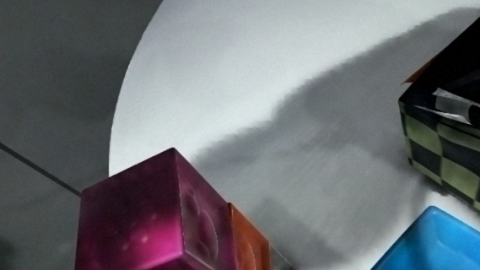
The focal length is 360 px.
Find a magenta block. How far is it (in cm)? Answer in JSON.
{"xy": [161, 247], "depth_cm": 13.9}
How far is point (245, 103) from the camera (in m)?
0.394
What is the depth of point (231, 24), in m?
0.483
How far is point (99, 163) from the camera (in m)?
1.139
